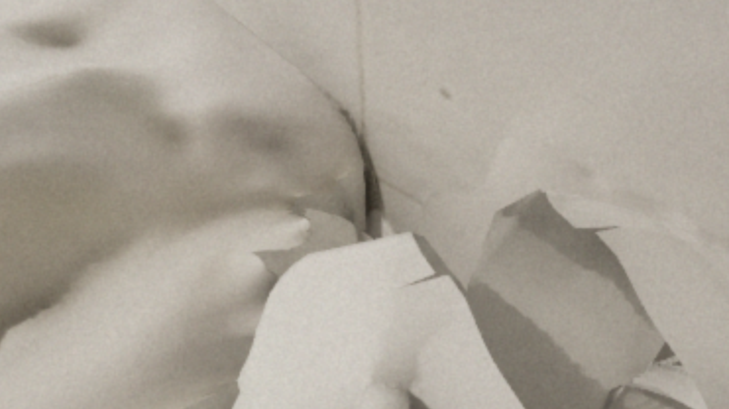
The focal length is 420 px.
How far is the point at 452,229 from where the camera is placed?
27.2 cm

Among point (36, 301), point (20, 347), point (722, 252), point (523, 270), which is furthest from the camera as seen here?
point (36, 301)

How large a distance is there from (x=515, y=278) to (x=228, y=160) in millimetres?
183

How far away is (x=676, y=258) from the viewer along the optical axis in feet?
0.274

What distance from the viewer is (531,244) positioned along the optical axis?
0.414 feet

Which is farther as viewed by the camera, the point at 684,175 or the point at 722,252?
the point at 684,175

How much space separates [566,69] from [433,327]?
0.472 feet

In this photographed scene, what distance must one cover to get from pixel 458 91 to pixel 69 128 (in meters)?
0.192

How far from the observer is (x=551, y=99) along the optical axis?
184mm

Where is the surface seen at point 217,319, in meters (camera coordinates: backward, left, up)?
(-0.184, 0.059, -0.048)

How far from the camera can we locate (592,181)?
182 mm

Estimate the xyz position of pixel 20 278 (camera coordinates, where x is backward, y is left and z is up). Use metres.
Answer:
(-0.200, 0.148, -0.032)

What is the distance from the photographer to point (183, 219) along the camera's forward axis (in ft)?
0.789

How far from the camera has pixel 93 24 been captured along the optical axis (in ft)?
0.963

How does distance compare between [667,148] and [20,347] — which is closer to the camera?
[667,148]

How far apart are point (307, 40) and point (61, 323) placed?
237mm

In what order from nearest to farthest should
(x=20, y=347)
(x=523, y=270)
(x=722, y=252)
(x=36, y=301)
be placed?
(x=722, y=252) < (x=523, y=270) < (x=20, y=347) < (x=36, y=301)

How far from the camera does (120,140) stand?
0.227 meters

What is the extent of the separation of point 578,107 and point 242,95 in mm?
183

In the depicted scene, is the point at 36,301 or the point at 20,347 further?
the point at 36,301

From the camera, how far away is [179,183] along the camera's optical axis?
0.797 feet

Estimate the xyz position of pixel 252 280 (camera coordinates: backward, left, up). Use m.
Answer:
(-0.193, 0.047, -0.033)

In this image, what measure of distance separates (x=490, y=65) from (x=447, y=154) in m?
0.063
